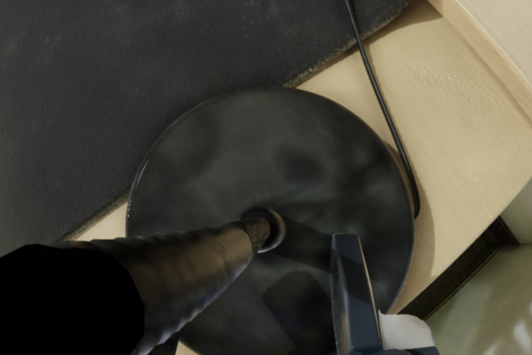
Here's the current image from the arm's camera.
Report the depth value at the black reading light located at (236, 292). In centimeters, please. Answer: around 13.7 cm
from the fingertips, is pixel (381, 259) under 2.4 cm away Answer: no
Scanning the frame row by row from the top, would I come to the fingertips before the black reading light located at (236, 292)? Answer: yes
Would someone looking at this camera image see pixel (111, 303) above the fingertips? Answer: no
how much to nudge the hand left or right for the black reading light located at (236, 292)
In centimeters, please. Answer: 1.1 cm to the left
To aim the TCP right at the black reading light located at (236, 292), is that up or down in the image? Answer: down
